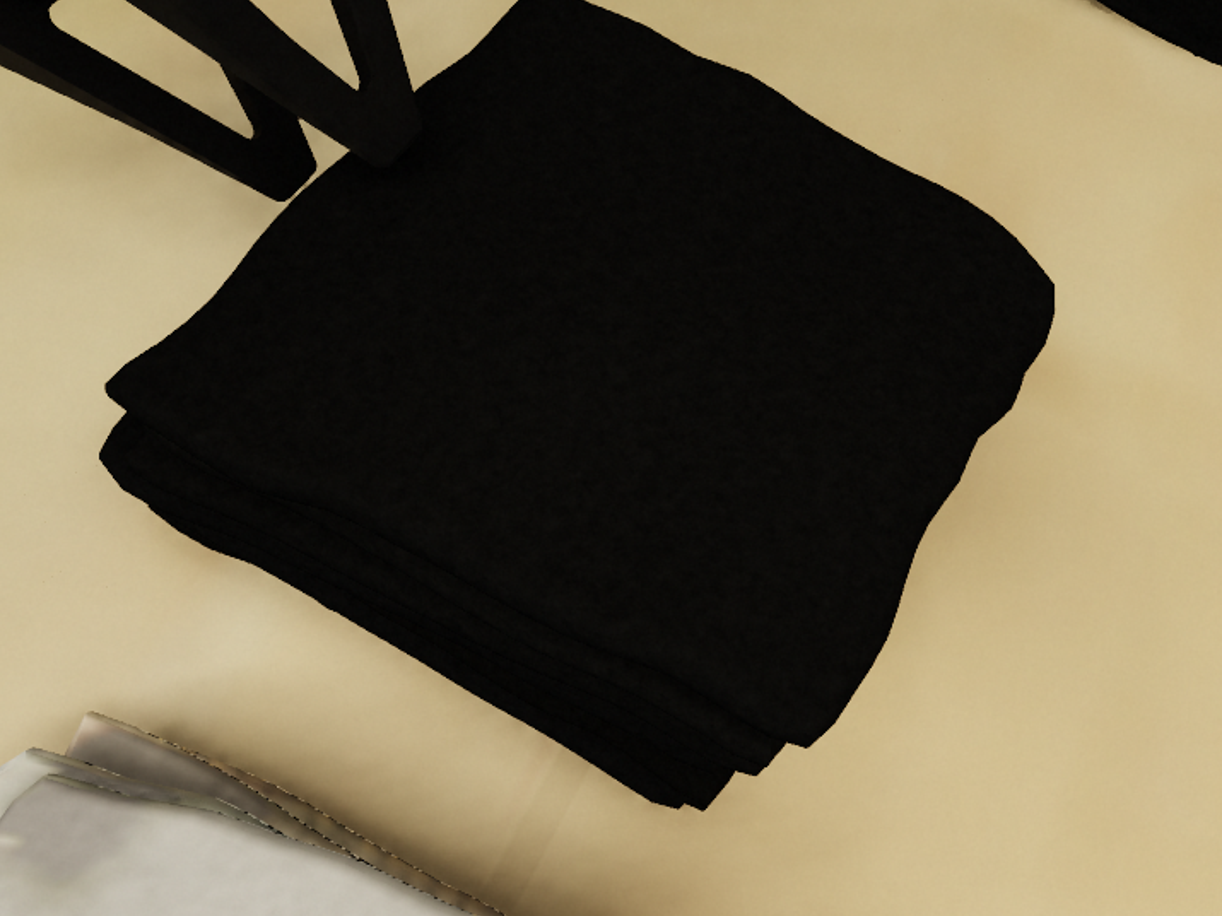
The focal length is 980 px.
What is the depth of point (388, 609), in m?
0.238
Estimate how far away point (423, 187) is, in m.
0.234
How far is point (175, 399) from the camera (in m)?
0.208
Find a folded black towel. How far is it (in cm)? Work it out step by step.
Position in the image: (754, 409)
Edges: (312, 181), (934, 516)
Size in the image = sqrt((934 - 312)**2 + (516 - 181)**2) = 706 px
Actual size ~ 16.3 cm
Depth = focal length * actual size / size in the image = 980 * 16.3 / 706 = 22.6 cm
